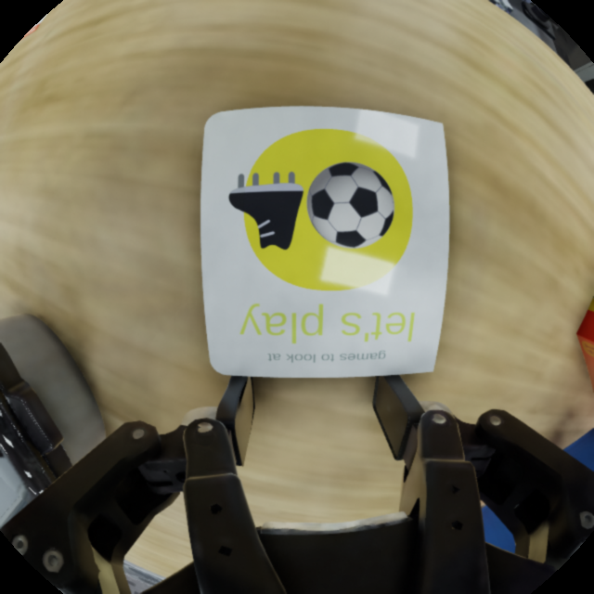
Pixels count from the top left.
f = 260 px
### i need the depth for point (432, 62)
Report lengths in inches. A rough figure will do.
3 in.

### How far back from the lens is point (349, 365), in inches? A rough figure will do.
4 in.

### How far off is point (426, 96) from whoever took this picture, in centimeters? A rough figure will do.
8 cm.

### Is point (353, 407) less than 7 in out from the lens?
Yep.

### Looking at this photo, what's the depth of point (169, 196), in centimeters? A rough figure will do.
9 cm.

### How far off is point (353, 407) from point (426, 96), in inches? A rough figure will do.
6 in.

